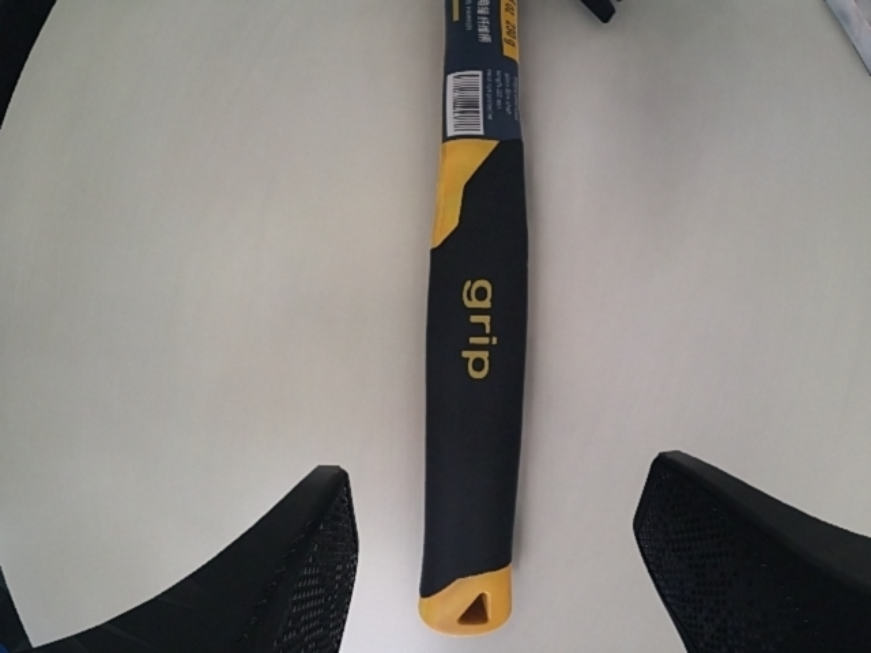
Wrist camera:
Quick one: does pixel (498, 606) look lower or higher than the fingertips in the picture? lower
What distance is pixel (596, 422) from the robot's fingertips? 8.0 cm
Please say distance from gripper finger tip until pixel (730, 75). 19.3 cm
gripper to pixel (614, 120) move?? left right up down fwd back right: 5.2 cm, then up: 9.1 cm, then forward: 8.2 cm
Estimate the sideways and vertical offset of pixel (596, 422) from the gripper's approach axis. right: 4.5 cm, then down: 1.8 cm
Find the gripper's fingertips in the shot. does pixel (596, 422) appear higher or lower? higher
